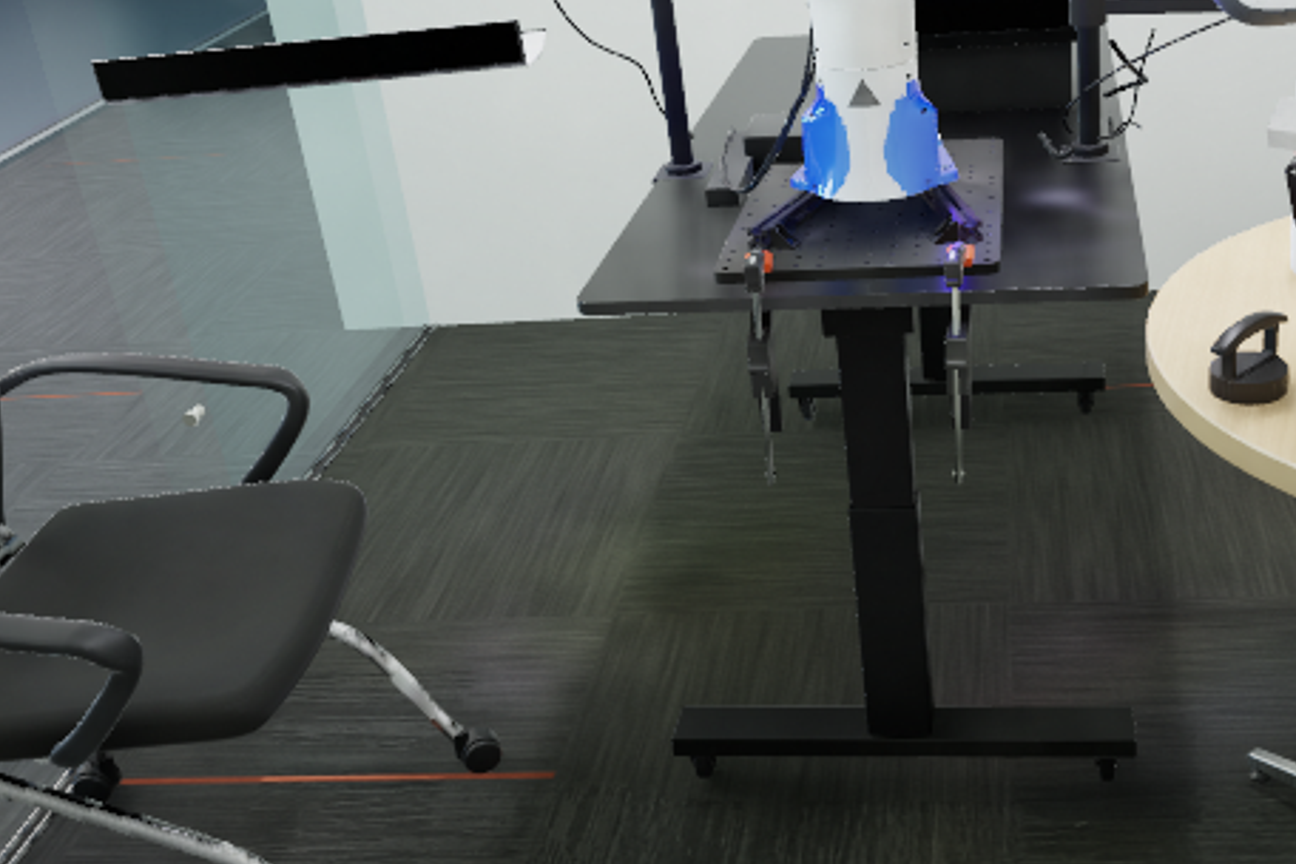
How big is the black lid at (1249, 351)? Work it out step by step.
Actual size ≈ 7.7 cm
Opposite edges: (1249, 316), (1249, 406)
Size in pixels = 406 - 316 = 90 px
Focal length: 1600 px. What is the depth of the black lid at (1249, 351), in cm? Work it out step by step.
Depth = focal length * actual size / size in pixels = 1600 * 7.7 / 90 = 136.9 cm
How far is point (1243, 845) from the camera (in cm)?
188.4
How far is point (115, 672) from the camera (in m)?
1.480
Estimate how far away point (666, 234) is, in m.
1.871
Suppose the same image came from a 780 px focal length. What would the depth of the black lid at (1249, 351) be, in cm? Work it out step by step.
Depth = focal length * actual size / size in pixels = 780 * 7.7 / 90 = 66.7 cm
